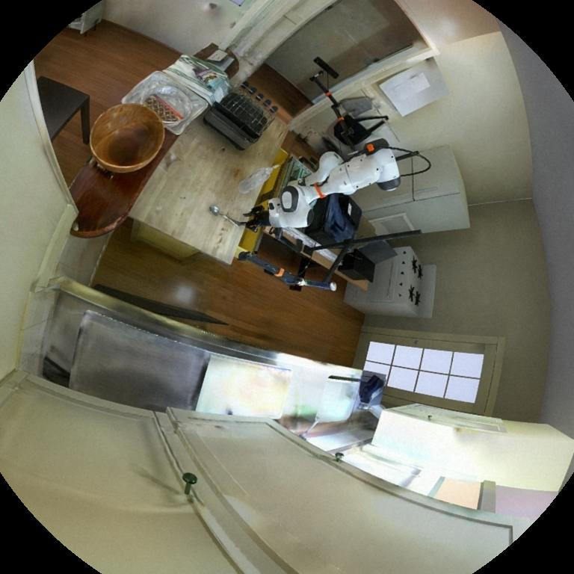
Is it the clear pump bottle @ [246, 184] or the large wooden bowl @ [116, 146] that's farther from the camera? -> The clear pump bottle
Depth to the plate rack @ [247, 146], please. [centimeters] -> ~107.0 cm
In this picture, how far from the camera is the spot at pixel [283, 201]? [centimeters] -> ~89.9 cm
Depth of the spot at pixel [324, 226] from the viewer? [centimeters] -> ~127.0 cm
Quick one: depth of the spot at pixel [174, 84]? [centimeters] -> ~66.9 cm
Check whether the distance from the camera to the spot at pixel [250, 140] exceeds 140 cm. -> No
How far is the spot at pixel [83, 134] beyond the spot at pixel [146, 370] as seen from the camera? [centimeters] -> ~42.6 cm
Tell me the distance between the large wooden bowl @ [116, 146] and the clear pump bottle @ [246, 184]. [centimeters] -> ~63.7 cm
